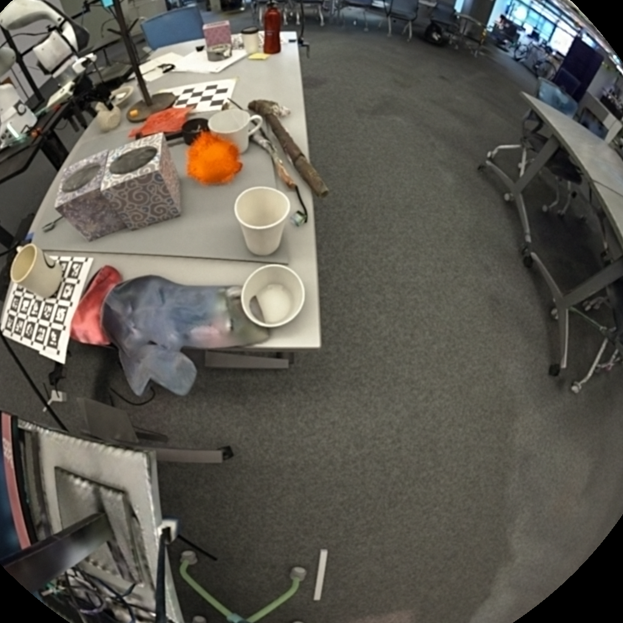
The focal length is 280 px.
Q1. How much greater is the camera distance to the chair at pixel <294, 575> than to the tissue box at pixel <128, 175>?
Options: 50 mm | 218 mm | 104 mm | 457 mm
A1. 457 mm

Q2. How much greater is the camera distance to the white cup at pixel <257, 220> than to the blue cloth at pixel <144, 303>?
Options: 193 mm | 110 mm | 62 mm
A2. 62 mm

Q3. How much greater is the camera distance to the surface at <170, 480> than to the stand at pixel <153, 105>?
Options: 761 mm | 352 mm | 1645 mm
A3. 352 mm

Q4. Next, the distance between the stand at pixel <153, 105> and the tissue box at pixel <128, 175>.
Options: 255 mm | 1048 mm | 2125 mm | 517 mm
A4. 517 mm

